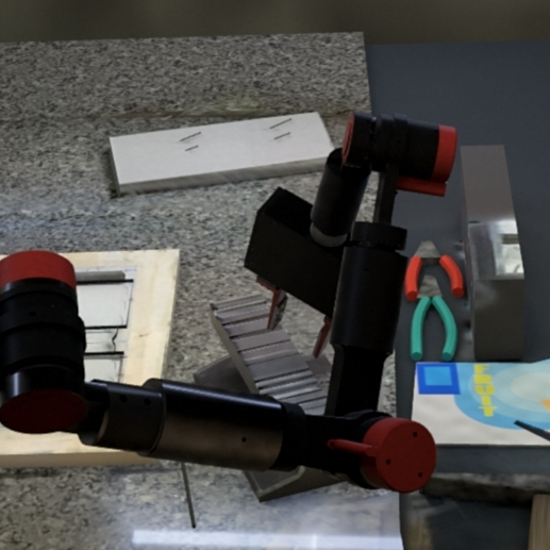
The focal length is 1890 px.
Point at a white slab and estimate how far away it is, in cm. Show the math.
Position in the image: (289, 153)
Edge pixels: (115, 166), (330, 139)
Size in pixels = √((330 - 115)² + (166 - 139)²) = 217 px
Physical size ≈ 29.6 cm
Distance from the camera = focal length × physical size / size in pixels = 1890 × 29.6 / 217 = 257.8 cm
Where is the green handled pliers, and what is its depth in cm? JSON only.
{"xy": [430, 290], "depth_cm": 228.3}
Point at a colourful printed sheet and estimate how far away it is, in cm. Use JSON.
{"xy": [477, 412], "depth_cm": 208.0}
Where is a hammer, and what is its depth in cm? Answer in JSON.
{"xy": [471, 487], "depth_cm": 194.2}
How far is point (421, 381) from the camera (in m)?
2.137
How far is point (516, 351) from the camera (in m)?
2.159
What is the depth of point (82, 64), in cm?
287.9
